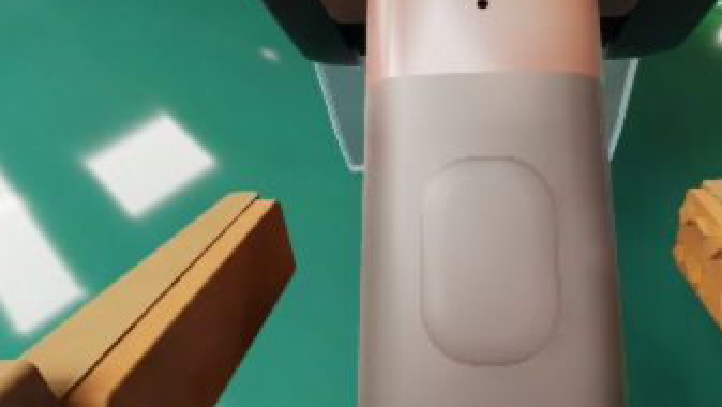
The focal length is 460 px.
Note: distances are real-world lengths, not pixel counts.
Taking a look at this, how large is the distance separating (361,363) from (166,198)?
0.14 m

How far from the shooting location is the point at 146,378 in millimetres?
44

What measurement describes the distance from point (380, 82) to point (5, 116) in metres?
0.22

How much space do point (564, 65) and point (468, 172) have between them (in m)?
0.02

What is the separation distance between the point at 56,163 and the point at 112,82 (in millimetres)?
43

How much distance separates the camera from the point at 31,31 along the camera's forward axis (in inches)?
10.15

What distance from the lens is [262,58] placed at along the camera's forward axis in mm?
214

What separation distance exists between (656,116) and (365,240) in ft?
0.49

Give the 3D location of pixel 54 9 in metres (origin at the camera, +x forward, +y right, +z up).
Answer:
(0.266, -0.136, 0.092)

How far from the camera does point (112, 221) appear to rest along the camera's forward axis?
18.0cm

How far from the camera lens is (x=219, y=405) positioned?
0.13 metres

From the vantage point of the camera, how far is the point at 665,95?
0.15 metres

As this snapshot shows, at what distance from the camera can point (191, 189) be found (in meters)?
0.18

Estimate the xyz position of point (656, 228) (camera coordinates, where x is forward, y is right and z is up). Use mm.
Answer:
(127, 94, -8)

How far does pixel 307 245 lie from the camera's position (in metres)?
0.16

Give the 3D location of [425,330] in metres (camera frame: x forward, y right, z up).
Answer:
(0.047, 0.007, -0.013)

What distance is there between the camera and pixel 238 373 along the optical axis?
0.453 ft

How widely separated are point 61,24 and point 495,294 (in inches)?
10.70
